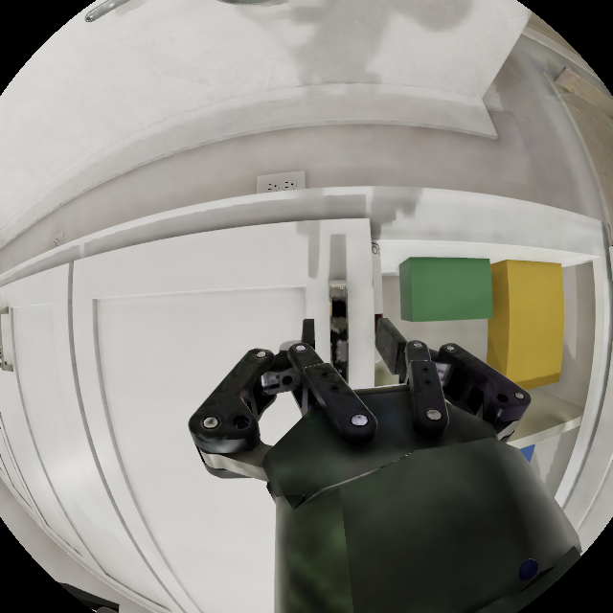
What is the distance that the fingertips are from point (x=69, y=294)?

Approx. 0.371 m.

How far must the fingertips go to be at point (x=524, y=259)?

Approx. 0.302 m.

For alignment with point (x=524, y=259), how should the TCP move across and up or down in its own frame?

0.280 m right / 0.043 m up.

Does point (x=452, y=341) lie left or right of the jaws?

Right.

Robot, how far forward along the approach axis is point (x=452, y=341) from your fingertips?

Approx. 0.257 m.

